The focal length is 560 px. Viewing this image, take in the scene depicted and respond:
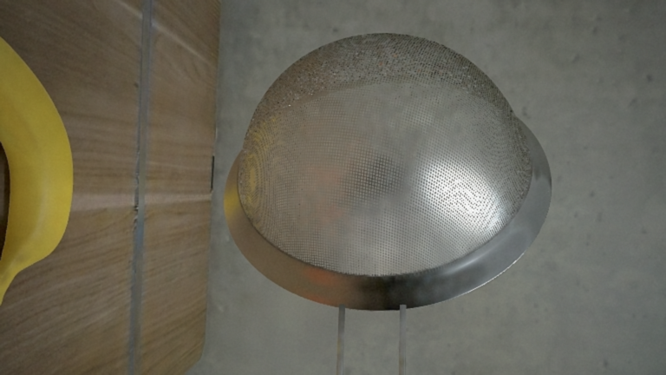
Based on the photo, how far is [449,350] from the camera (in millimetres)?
734

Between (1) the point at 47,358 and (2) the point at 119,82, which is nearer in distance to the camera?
(1) the point at 47,358

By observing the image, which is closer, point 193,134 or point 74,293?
point 74,293

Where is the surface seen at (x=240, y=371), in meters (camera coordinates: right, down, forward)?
(-0.125, 0.249, 0.753)

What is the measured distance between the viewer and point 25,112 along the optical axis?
30.9 cm

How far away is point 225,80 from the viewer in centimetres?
75.6

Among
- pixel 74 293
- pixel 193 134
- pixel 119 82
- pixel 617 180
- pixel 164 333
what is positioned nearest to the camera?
pixel 74 293

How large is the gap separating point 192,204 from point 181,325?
144mm

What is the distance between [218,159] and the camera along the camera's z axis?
0.76m

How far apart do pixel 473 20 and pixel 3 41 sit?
23.14 inches

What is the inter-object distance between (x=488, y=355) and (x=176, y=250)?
0.42m

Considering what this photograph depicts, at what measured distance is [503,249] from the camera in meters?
0.20

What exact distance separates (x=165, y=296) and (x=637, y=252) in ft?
1.93

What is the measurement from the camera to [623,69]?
0.72 metres

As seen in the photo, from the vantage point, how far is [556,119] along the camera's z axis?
0.73m

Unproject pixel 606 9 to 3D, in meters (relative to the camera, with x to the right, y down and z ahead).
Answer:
(0.356, -0.232, 0.723)

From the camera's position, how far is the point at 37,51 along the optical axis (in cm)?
36.7
